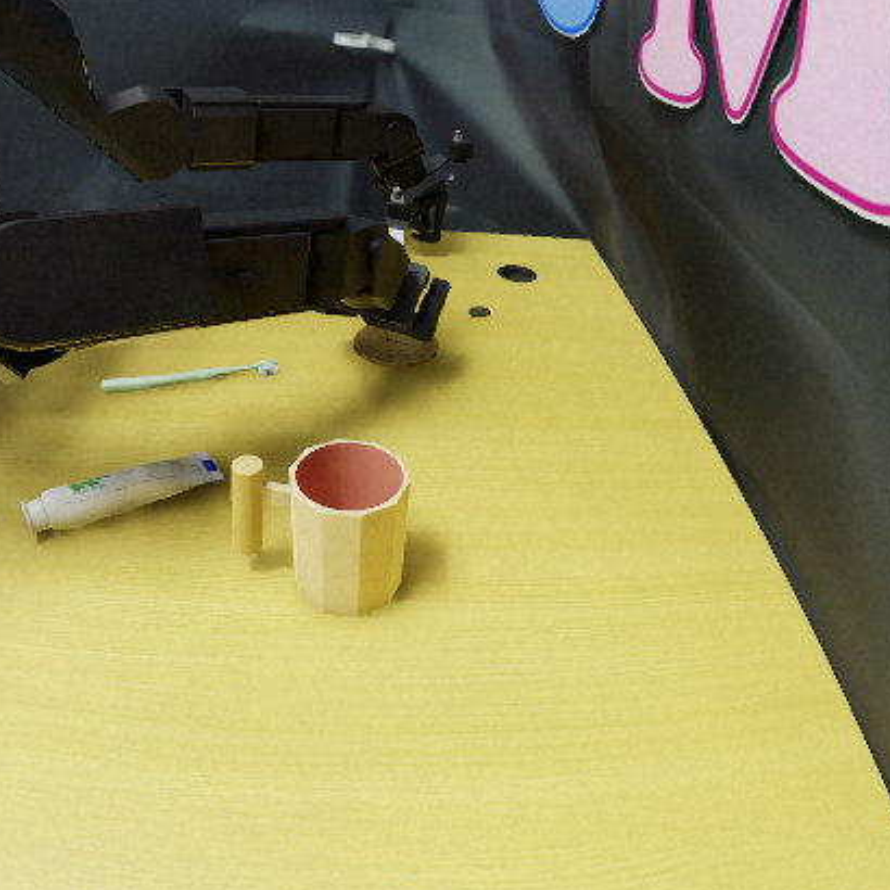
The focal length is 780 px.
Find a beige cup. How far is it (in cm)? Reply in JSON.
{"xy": [346, 550], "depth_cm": 51.2}
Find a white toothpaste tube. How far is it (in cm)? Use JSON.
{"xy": [74, 504], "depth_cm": 58.6}
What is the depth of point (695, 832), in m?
0.413
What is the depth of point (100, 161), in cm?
152.8
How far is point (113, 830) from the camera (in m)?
0.390
